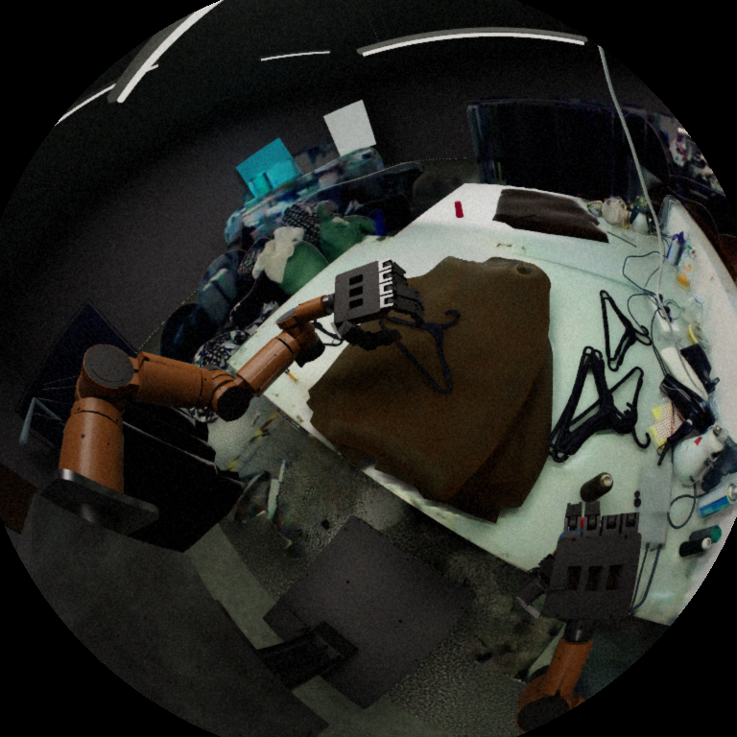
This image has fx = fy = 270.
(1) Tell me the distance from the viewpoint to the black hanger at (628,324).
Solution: 24.4 inches
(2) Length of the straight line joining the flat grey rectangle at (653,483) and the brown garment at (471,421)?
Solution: 20.6 inches
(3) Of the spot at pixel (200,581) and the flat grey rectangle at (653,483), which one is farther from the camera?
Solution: The flat grey rectangle at (653,483)
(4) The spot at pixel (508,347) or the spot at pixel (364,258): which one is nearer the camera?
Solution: The spot at pixel (508,347)
